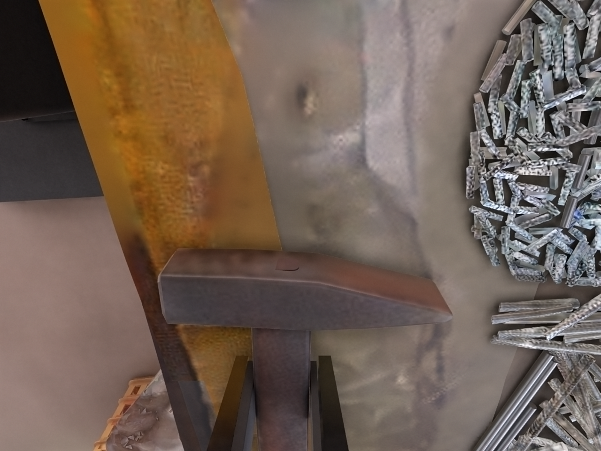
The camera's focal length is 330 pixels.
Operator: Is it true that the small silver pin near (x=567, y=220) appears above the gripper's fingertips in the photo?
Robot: Yes.
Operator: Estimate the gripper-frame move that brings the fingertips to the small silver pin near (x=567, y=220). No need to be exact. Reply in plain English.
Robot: Seen from the gripper's frame, the fingertips reach the small silver pin near (x=567, y=220) by moving 8 cm right, 5 cm up and 1 cm forward.
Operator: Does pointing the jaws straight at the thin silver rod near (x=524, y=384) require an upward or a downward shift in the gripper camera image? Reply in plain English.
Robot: In the camera picture, the jaws need to travel toward the thin silver rod near (x=524, y=384) by going down.
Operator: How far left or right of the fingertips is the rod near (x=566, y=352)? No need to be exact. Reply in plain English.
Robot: The side offset from the fingertips to the rod near (x=566, y=352) works out to 10 cm right.
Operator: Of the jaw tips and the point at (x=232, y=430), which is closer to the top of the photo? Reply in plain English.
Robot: The jaw tips are closer to the top edge than the point at (x=232, y=430).
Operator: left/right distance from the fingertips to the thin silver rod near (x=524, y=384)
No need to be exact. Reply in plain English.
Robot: The lateral move that lines the hand up with the thin silver rod near (x=524, y=384) is 9 cm right.
